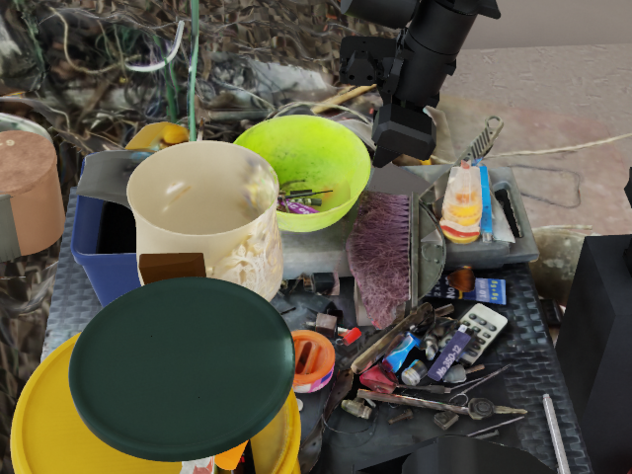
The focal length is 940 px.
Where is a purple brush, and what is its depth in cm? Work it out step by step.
Location: (391, 272)
Opposite edges: (347, 259), (409, 259)
Size in the image = 409 - 347 = 62 px
True size: about 7.4 cm
Distance = focal length * true size / size in the image = 940 * 7.4 / 62 = 112.2 cm
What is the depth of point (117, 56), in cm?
243.0
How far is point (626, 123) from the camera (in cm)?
255.3
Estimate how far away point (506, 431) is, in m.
1.022
